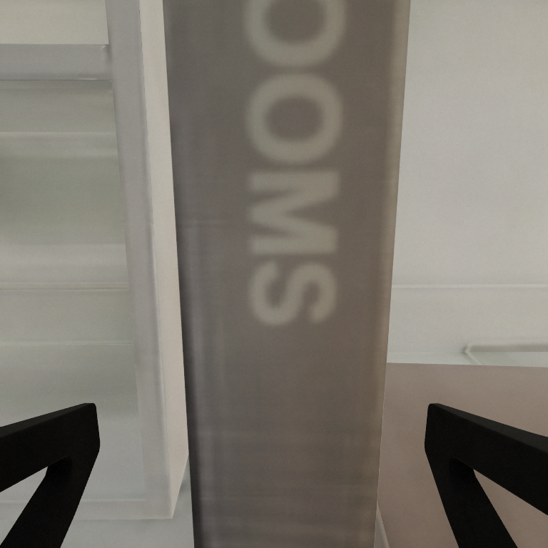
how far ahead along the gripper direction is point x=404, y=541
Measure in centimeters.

Approximately 1.9 centimeters

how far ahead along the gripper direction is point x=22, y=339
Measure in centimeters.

Approximately 32.2 centimeters

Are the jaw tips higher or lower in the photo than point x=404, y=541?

Higher

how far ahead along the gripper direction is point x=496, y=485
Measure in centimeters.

Approximately 4.6 centimeters

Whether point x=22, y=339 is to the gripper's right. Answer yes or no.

No

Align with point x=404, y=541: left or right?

Right

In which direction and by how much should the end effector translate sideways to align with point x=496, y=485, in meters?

0.097 meters to the right

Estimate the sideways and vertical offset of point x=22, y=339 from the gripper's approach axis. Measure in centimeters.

27.7 centimeters to the left, 10.9 centimeters down

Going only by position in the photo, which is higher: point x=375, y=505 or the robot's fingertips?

The robot's fingertips

